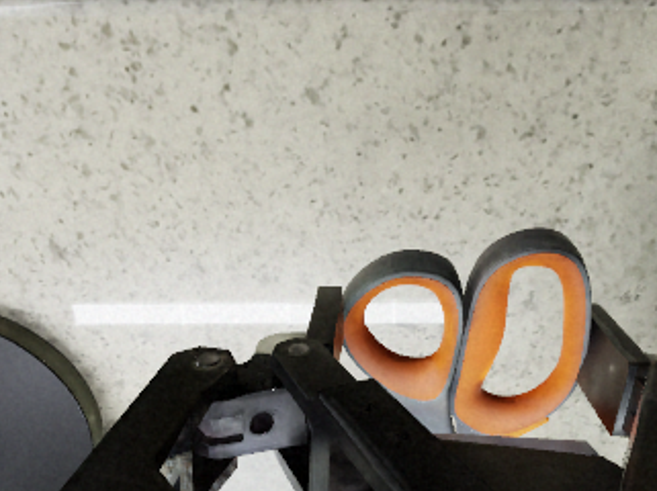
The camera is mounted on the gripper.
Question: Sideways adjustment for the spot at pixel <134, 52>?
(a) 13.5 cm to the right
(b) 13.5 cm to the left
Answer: b

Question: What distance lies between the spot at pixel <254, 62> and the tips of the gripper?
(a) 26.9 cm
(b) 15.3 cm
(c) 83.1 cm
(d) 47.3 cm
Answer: b

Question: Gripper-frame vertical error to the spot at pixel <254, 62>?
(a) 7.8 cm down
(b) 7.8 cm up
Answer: b

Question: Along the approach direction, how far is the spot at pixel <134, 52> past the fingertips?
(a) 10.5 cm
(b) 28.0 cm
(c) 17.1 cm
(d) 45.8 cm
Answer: a

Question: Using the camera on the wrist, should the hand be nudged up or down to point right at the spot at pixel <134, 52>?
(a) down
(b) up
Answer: b

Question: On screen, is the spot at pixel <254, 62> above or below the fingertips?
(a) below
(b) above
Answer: b

